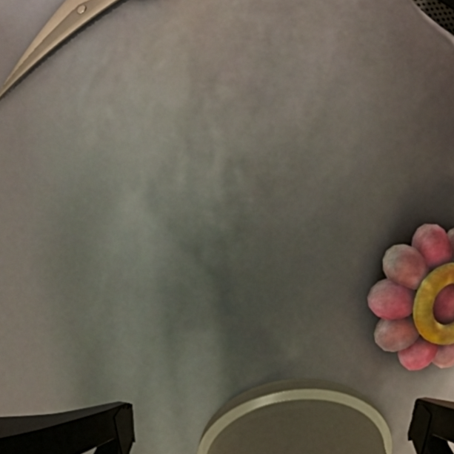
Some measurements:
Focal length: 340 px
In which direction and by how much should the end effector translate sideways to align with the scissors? From here, 4.1 inches left.
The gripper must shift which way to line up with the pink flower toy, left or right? For the pink flower toy, it's right.
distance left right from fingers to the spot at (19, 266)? Should be 5.3 inches left.
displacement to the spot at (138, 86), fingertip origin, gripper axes Should be 2.5 inches left, 5.1 inches up and 2.2 inches forward.
